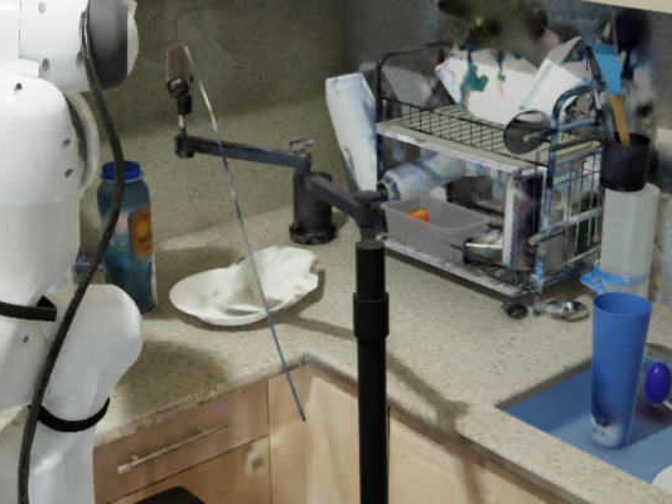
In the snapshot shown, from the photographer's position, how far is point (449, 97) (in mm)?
2370

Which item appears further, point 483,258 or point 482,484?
point 483,258

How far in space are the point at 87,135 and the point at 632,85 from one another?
3.175ft

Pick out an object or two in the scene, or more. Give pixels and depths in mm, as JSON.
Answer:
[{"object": "blue cup", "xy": [613, 311], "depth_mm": 1861}, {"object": "black dish rack", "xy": [463, 130], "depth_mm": 2169}]

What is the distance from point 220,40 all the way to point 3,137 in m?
1.388

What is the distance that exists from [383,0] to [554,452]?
3.982 feet

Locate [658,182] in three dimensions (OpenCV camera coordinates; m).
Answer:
(0.585, -0.127, 2.051)

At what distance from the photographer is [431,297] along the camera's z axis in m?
2.140

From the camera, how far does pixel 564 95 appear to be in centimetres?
191.7

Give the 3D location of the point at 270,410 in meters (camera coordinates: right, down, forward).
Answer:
(-0.114, 0.276, 1.971)

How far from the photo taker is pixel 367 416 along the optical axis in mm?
1236

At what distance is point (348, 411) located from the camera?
6.320ft

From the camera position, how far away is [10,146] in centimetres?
104.2

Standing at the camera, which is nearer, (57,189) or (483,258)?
(57,189)

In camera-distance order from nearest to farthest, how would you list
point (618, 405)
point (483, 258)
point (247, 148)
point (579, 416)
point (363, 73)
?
point (247, 148) → point (618, 405) → point (579, 416) → point (483, 258) → point (363, 73)

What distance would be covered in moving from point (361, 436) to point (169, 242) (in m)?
1.249

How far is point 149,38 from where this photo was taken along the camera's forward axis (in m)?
2.269

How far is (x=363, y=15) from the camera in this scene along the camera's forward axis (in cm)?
253.8
